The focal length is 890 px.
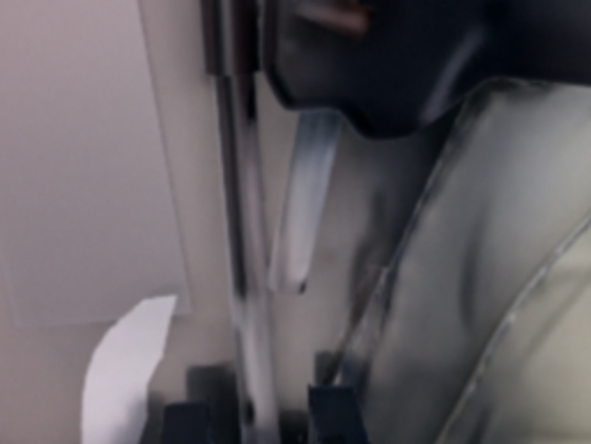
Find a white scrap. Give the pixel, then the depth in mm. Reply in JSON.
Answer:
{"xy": [113, 389], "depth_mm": 184}

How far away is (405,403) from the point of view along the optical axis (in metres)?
0.19

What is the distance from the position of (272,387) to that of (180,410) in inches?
1.00

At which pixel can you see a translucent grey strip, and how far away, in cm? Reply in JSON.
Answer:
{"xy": [60, 65], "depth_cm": 16.4}

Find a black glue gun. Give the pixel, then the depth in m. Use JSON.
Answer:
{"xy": [364, 3], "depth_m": 0.153}

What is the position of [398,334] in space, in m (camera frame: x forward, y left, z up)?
(0.183, -0.021, -0.023)

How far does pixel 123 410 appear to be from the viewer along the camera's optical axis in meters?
0.19

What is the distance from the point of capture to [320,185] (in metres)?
0.17

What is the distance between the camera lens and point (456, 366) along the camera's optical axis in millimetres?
188

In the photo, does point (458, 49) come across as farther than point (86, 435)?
No

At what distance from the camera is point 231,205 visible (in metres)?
0.17

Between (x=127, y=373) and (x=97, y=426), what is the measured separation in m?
0.01

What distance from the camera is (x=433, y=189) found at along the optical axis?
0.17 meters

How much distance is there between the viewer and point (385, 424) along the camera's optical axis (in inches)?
7.43

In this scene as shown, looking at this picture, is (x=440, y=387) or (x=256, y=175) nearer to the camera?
(x=256, y=175)

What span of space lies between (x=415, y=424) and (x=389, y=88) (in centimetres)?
7.5

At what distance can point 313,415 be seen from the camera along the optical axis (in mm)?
160

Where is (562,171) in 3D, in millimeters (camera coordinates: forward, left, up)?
(178, -54, 10)
